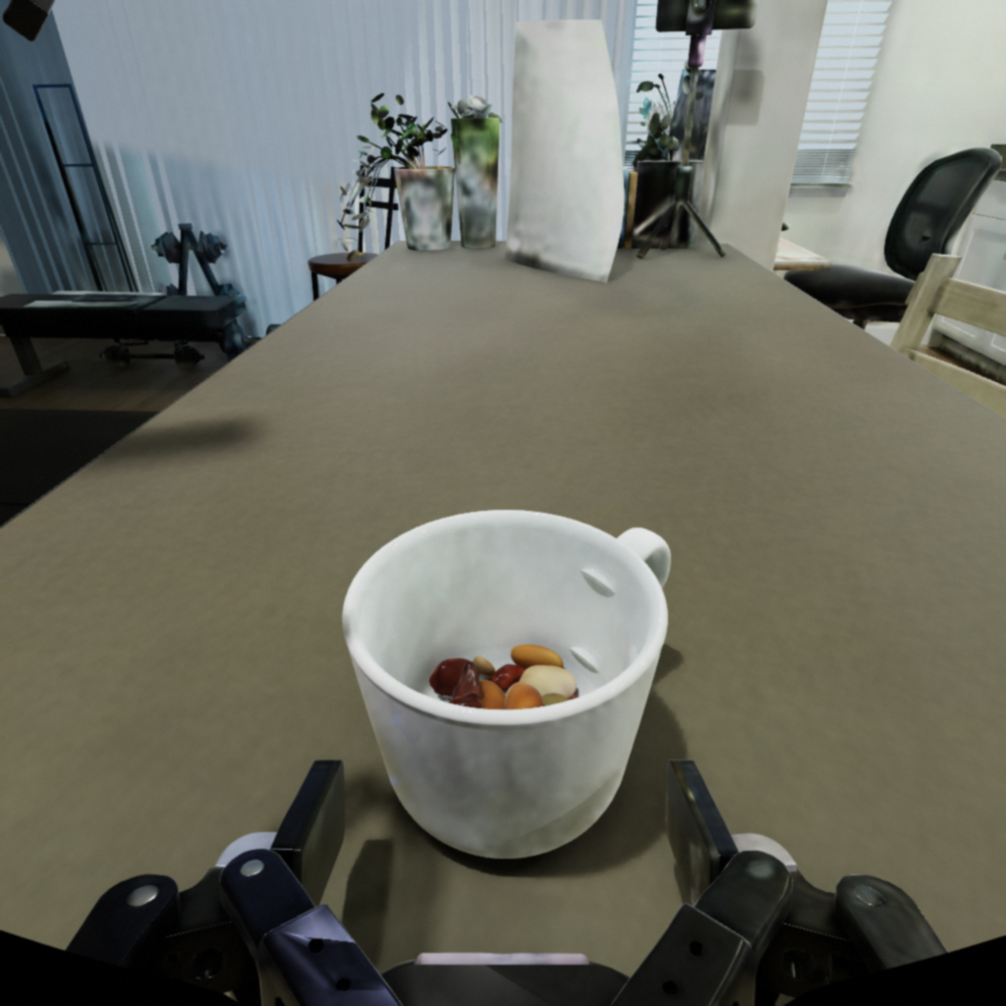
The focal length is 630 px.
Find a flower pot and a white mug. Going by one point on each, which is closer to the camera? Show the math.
Flower pot: at (474, 133), depth ≈ 105.3 cm
White mug: at (541, 560), depth ≈ 21.9 cm
Comparison: 21.9 < 105.3
Closer: white mug
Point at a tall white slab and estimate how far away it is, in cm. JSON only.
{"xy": [562, 196], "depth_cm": 94.1}
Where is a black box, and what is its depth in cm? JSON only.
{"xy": [662, 179], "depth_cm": 108.9}
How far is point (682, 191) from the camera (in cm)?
103.4
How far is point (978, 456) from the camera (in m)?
0.415
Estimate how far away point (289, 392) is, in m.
0.525
